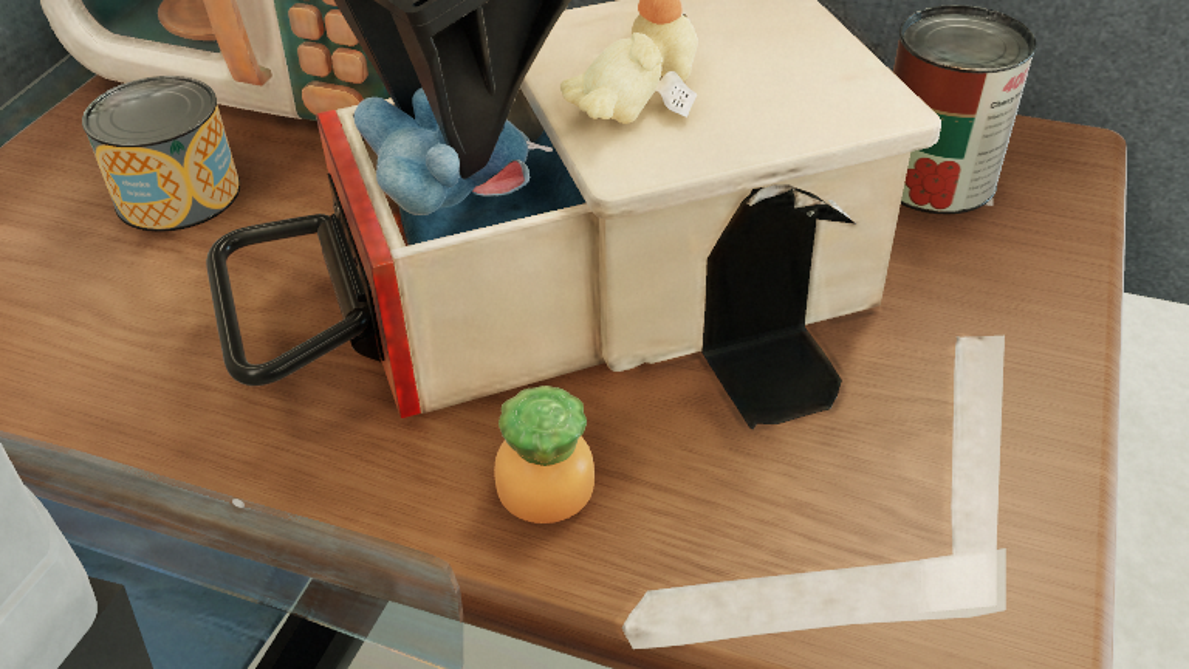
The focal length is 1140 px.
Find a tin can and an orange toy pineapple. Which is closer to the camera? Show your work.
Tin can: pixel (178, 129), depth ≈ 55.0 cm
Orange toy pineapple: pixel (547, 485), depth ≈ 42.2 cm
Compare the depths: 42.2 < 55.0
Closer: orange toy pineapple
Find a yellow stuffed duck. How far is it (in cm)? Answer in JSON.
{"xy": [649, 54], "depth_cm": 44.3}
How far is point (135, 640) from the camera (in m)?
0.27
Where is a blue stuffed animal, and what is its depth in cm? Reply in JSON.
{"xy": [414, 158], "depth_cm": 44.5}
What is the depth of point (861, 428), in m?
0.47
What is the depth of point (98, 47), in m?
0.65
